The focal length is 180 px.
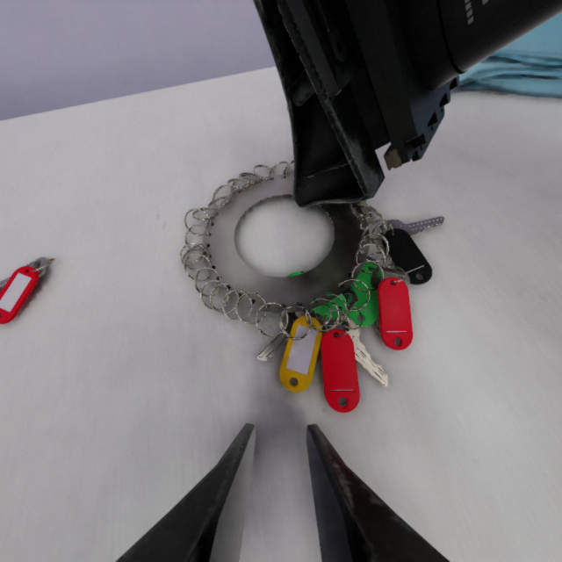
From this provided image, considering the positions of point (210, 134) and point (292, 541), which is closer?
point (292, 541)

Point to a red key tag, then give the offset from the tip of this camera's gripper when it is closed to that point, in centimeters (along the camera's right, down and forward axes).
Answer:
[335, 357], offset (3.5, -2.5, 2.3)

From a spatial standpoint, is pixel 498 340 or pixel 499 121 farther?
pixel 499 121

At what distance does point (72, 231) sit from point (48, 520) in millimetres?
212

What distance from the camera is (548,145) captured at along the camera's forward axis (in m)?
0.189

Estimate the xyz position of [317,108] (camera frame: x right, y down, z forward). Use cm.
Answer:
(2.0, -9.6, 10.2)

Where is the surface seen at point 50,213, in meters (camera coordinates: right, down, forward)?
(-0.238, -0.069, 0.191)

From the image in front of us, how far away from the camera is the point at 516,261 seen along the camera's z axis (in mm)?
146

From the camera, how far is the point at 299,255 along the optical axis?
0.158 meters

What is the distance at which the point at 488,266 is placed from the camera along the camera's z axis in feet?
0.476

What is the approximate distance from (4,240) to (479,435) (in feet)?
1.361

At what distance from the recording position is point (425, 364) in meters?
0.122

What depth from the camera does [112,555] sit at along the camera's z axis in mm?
98

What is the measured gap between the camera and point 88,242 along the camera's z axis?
17.5 centimetres

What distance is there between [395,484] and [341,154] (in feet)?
0.629

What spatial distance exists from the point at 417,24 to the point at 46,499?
0.289 meters

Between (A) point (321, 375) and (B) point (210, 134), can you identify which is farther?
(B) point (210, 134)

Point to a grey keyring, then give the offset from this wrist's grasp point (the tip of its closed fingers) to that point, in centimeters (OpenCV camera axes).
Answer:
[279, 186], offset (-0.1, -16.6, 8.0)

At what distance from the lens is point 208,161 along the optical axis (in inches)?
8.19
